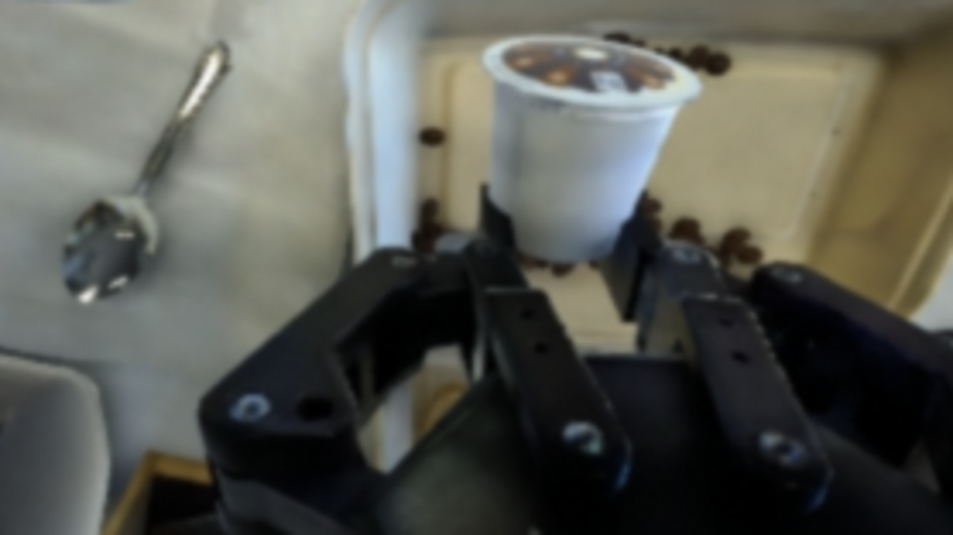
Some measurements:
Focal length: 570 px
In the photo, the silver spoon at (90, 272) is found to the left of the gripper.
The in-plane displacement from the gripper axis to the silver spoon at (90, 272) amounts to 0.20 m left and 0.07 m down.
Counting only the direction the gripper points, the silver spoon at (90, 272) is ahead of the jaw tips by 0.07 m.
